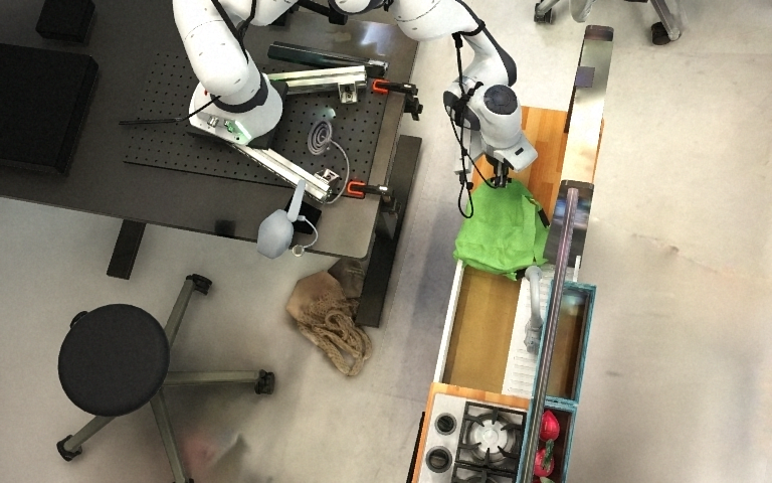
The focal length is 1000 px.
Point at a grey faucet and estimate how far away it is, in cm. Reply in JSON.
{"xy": [534, 280], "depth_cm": 213.2}
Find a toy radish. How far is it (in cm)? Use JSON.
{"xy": [552, 424], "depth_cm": 208.2}
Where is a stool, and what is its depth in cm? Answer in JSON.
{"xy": [99, 375], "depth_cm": 259.0}
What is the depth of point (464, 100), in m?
2.105
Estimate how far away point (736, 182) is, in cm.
295.5
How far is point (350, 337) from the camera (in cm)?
293.7
